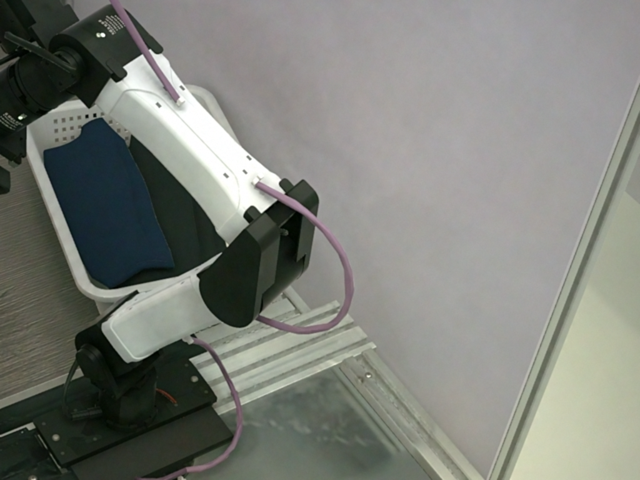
Can you tell me which is farther away, pixel 458,403 or pixel 620,118?
It would be pixel 458,403.
How far back from the lens is pixel 190,98? (Unit: metres)
Pixel 190,98 sits about 1.2 meters away.
From where this photo was taken, how far away is pixel 362,367? (Unit: metres)
1.6 meters, roughly.
